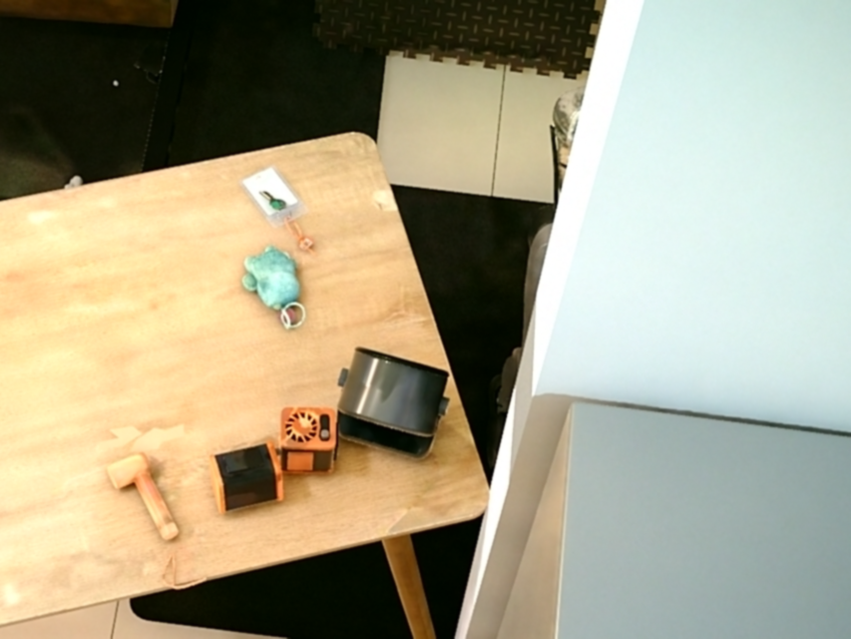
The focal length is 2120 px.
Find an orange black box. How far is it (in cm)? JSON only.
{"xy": [249, 478], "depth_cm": 304.8}
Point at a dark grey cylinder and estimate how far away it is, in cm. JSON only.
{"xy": [388, 406], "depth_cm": 302.9}
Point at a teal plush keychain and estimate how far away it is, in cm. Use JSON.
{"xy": [270, 288], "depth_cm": 325.9}
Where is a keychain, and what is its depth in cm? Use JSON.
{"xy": [261, 188], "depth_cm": 337.6}
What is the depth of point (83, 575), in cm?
305.1
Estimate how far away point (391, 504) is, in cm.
312.8
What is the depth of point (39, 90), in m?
4.37
